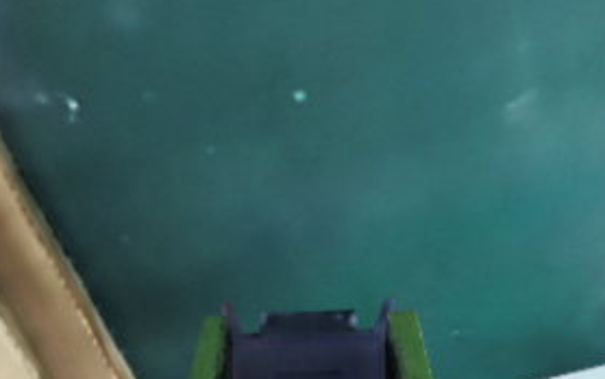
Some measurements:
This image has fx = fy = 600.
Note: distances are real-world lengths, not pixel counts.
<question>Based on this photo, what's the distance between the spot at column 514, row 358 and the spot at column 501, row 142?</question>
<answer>16.5 cm</answer>
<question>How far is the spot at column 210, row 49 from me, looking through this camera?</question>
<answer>33.2 cm</answer>
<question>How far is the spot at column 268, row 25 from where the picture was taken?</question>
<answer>32.7 cm</answer>
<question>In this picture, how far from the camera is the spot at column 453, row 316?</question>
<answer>41.0 cm</answer>
